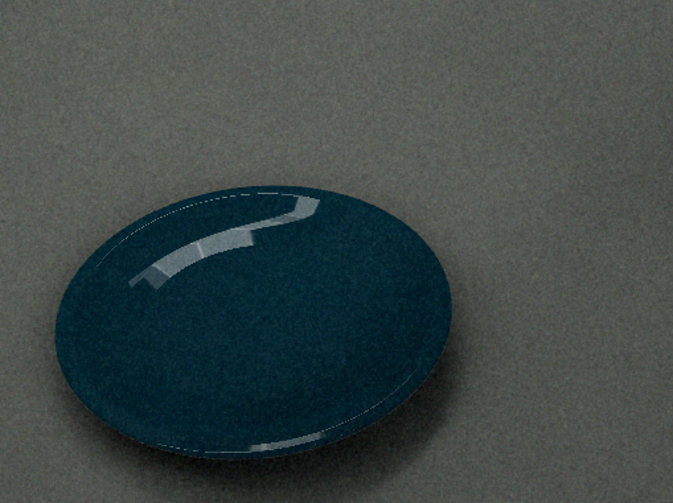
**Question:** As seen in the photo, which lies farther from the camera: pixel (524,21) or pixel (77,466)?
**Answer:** Pixel (524,21).

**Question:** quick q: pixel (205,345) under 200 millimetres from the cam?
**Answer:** Nope.

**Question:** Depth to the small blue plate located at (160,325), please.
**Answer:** 258 millimetres.

